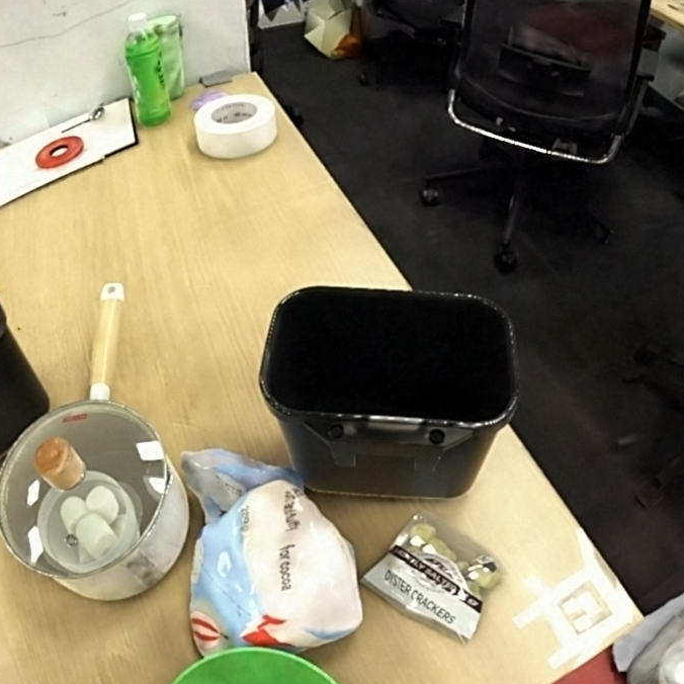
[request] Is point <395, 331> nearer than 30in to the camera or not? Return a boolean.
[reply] True
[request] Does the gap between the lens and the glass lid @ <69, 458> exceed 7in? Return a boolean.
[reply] True
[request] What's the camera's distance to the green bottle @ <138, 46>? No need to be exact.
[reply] About 34in
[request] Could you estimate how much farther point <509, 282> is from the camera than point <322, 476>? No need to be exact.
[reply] About 50in
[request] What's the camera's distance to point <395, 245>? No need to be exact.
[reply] About 74in
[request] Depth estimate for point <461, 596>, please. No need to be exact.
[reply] About 18in
